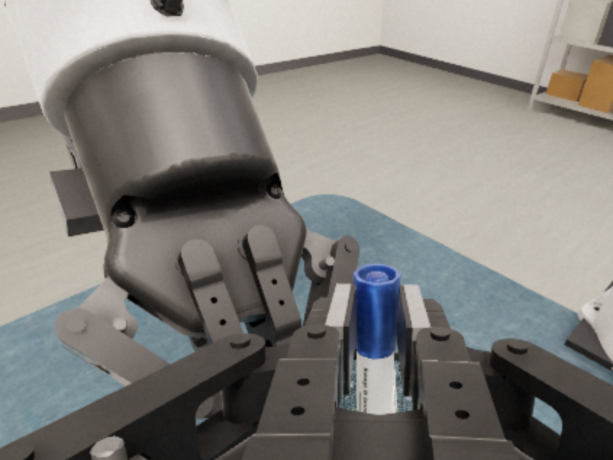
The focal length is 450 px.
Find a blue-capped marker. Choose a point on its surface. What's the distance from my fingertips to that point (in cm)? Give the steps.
Where the fingertips would meet: pixel (376, 318), depth ≈ 15.4 cm
Blue-capped marker: pixel (380, 375), depth ≈ 16.6 cm
Forward = object depth − fingertip depth = 16.6 − 15.4 = 1.2 cm
Right of the fingertips ≈ 0.2 cm
Down from the fingertips ≈ 2.2 cm
Straight-line distance = √(forward² + right² + down²) = √(1.2² + 0.2² + 2.2²) = 2.5 cm
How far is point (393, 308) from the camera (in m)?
0.155
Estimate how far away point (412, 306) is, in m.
0.136
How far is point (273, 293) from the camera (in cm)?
18.3
